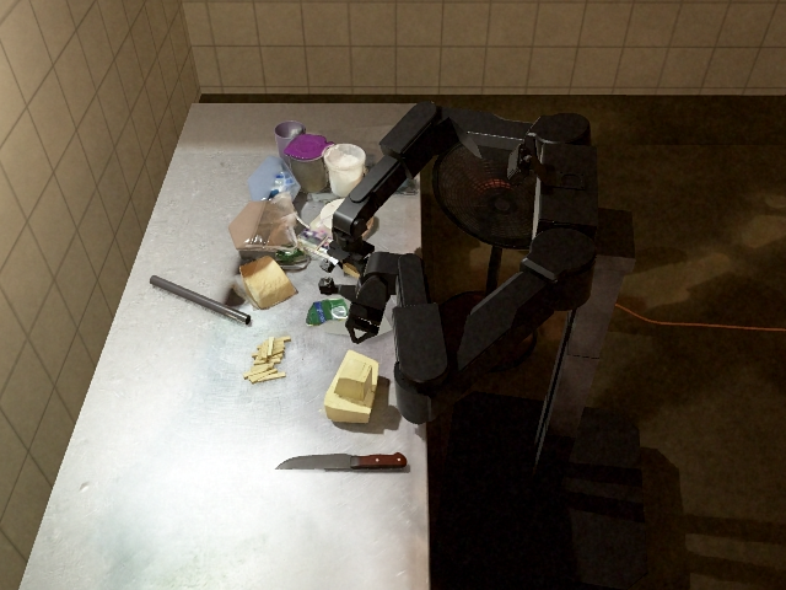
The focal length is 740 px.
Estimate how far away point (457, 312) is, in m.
3.05
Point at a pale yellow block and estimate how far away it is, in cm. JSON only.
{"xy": [343, 412], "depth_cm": 158.7}
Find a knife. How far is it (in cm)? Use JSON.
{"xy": [399, 462], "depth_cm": 153.0}
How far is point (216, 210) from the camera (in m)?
2.12
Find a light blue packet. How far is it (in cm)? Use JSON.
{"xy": [263, 182], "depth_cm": 210.9}
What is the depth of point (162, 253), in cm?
199.6
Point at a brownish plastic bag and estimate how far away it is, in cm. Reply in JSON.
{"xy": [260, 231], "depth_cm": 195.6}
